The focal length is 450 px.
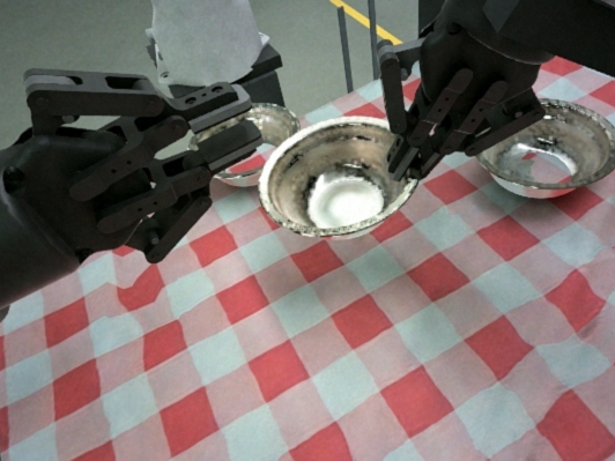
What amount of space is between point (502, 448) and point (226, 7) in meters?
0.60

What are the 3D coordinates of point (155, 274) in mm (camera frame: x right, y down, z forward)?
(-156, 45, 465)

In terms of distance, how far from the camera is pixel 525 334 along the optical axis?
356 mm

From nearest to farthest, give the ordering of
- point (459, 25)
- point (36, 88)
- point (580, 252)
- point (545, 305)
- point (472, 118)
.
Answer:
point (36, 88) → point (459, 25) → point (472, 118) → point (545, 305) → point (580, 252)

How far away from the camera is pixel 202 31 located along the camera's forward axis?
0.61 meters

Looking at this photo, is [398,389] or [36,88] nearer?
[36,88]

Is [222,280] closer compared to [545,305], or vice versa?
[545,305]

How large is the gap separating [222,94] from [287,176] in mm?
155

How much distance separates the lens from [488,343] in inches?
14.06

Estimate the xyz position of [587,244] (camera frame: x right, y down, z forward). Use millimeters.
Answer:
(250, 12, 399)

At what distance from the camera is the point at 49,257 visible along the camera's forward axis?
225 mm

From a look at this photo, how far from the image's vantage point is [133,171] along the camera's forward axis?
240 millimetres

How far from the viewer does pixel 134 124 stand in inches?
9.62

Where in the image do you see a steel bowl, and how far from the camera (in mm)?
(568, 134), 462 mm

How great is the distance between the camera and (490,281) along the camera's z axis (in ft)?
1.29

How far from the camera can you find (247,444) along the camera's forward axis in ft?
1.12

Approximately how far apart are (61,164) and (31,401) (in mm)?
277
